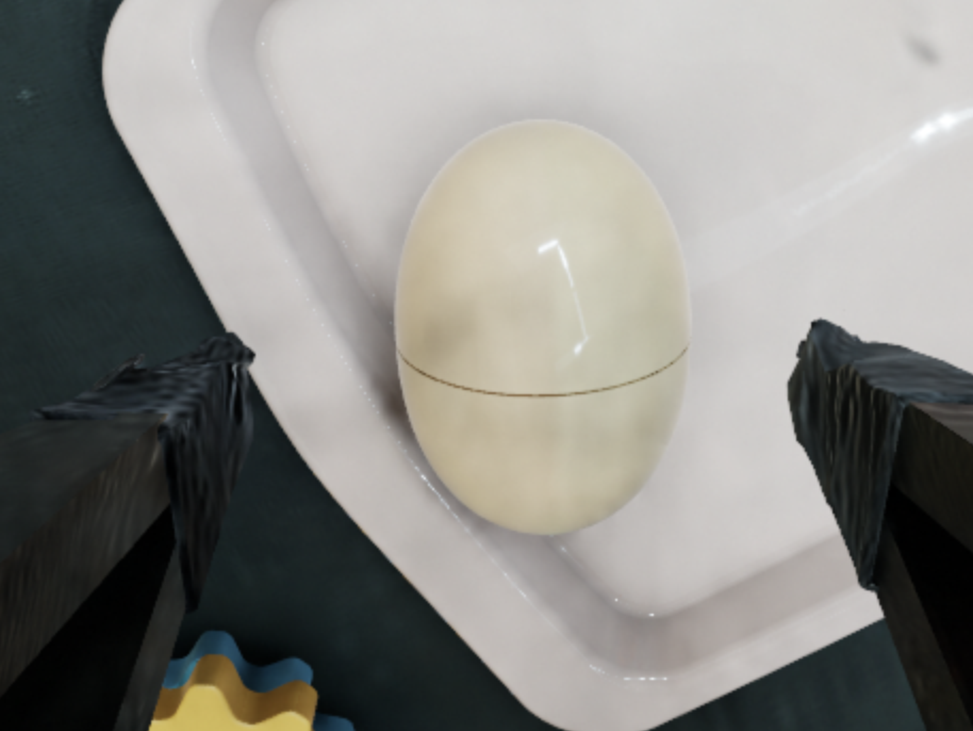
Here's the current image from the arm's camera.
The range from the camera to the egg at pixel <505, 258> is 161 millimetres.
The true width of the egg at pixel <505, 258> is 39 millimetres.
